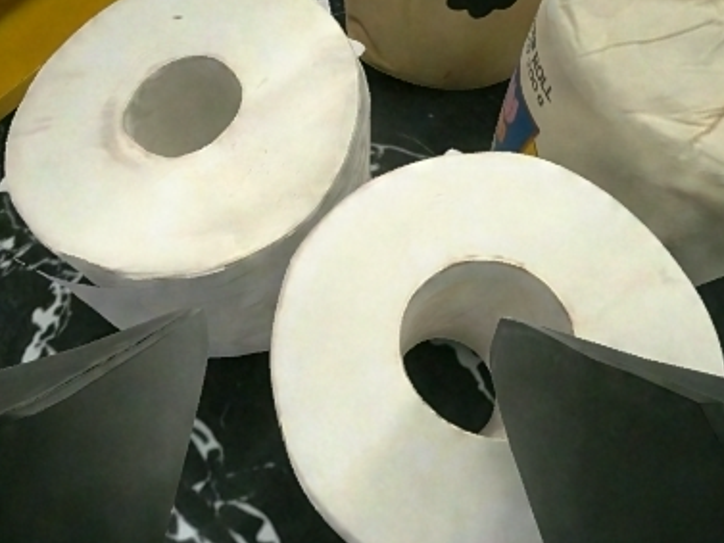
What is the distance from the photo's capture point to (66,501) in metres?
0.055

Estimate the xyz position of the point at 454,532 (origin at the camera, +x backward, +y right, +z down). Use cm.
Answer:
(-12.0, 1.9, 5.3)

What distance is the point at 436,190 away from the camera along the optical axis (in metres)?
0.143

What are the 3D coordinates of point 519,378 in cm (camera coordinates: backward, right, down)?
(-10.4, 2.9, 1.9)

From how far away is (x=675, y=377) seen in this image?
6.7 cm

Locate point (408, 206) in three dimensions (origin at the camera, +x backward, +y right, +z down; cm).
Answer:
(-14.2, 1.2, -1.8)

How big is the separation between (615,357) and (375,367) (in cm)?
6.2

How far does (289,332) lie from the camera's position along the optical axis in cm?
13.4

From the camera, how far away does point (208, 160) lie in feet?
0.486

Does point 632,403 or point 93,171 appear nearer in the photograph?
point 632,403

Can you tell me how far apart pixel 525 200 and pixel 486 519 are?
0.247 feet

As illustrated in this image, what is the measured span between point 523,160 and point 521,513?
8.5 cm

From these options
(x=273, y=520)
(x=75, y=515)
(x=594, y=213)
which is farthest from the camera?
(x=273, y=520)

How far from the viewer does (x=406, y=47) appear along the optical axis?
0.798ft

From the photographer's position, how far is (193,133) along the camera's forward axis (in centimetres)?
19.4

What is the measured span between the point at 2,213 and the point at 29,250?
0.028m

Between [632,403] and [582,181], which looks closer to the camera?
[632,403]

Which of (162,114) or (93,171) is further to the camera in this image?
(162,114)

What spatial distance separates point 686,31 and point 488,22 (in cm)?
10.4

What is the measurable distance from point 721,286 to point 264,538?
21.1cm

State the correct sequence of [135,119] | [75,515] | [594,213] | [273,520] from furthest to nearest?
1. [273,520]
2. [135,119]
3. [594,213]
4. [75,515]

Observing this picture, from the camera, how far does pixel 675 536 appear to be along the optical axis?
0.064 metres

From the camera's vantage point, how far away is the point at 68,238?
0.465 feet
